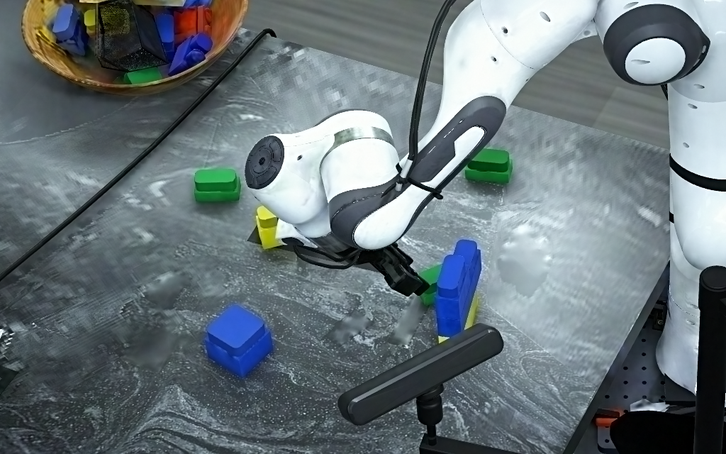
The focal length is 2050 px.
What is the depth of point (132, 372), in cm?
271.8
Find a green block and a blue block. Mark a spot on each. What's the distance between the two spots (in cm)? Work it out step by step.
Green block: pixel (210, 184), depth ~ 290.2 cm
Blue block: pixel (74, 28), depth ~ 312.1 cm
Difference across the image ~ 33.0 cm
Depth difference = 312.1 - 290.2 = 21.9 cm
Straight-line distance = sqrt(difference across the image**2 + depth difference**2) = sqrt(33.0**2 + 21.9**2) = 39.6 cm
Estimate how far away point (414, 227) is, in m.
2.855
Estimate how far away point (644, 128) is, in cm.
433.6
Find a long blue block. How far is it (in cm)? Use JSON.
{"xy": [468, 247], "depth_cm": 269.0}
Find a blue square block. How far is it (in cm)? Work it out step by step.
Pixel: (242, 342)
Opposite edges: (216, 362), (260, 318)
Size in pixels = sqrt((260 - 216)**2 + (362 - 318)**2) = 62 px
Physical size ~ 8.7 cm
Depth = focal length * physical size / size in pixels = 2050 * 8.7 / 62 = 287.7 cm
